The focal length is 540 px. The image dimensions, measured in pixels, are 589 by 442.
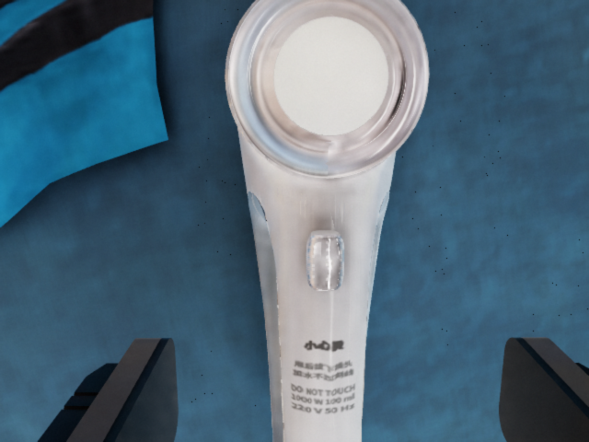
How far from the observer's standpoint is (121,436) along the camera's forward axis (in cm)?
7.6

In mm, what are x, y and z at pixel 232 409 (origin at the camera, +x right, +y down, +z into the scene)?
(-33, 99, 282)

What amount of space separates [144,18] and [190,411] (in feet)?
0.636

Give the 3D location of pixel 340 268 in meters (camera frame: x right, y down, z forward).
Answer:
(0.014, 0.015, 0.165)

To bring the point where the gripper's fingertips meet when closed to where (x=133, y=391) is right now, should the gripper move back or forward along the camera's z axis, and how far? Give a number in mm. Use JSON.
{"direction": "back", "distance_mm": 25}

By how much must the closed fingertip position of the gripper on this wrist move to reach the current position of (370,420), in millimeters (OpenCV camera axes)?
(31, 73, 173)

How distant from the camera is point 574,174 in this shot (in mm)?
253

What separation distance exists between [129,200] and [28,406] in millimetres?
126

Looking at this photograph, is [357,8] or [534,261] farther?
[534,261]

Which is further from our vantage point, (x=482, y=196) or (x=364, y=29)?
(x=482, y=196)

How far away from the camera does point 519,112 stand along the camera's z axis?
0.246 m

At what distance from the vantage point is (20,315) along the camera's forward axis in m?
0.270

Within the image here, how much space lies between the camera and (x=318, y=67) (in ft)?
0.450

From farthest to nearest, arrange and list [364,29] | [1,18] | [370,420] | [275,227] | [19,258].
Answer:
[370,420], [19,258], [1,18], [275,227], [364,29]

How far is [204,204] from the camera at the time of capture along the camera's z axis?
0.842ft

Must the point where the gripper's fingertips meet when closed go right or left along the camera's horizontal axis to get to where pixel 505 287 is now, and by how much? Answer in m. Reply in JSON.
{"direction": "right", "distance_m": 0.096}

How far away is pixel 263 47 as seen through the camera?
14.4 cm

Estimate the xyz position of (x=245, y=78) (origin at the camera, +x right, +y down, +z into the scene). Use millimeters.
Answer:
(-13, -39, 146)

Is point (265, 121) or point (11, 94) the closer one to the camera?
point (265, 121)

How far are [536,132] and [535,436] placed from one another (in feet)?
0.610

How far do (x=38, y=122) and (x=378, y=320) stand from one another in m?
0.186

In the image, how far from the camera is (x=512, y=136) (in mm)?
249

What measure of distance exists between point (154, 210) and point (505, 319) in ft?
0.598

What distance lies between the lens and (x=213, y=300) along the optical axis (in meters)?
0.268

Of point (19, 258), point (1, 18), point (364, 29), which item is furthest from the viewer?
point (19, 258)

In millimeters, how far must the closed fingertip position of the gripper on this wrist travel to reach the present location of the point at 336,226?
67

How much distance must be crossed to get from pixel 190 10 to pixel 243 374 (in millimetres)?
178
